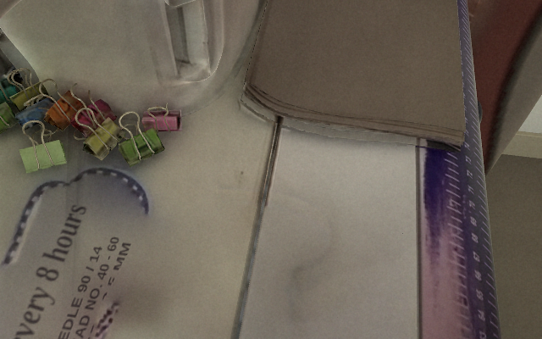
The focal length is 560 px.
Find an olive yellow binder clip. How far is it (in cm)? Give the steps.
Pixel: (106, 139)
Endpoints: (76, 115), (112, 149)
Span in pixels = sqrt((112 - 76)^2 + (149 - 115)^2) = 50 px
Physical span ≈ 2.4 cm
Distance = focal length * physical span / span in pixels = 560 * 2.4 / 50 = 26.9 cm
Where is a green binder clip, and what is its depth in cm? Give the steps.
Pixel: (141, 150)
Endpoints: (123, 113), (146, 159)
Span in pixels = sqrt((146 - 123)^2 + (159 - 113)^2) = 51 px
Physical span ≈ 2.5 cm
Distance = focal length * physical span / span in pixels = 560 * 2.5 / 51 = 27.5 cm
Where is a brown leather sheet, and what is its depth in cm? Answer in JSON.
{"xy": [303, 114], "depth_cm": 29.6}
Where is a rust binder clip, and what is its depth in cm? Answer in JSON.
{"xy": [59, 113], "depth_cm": 28.4}
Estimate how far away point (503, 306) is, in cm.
103.8
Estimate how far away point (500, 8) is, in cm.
70.6
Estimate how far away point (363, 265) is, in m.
0.249
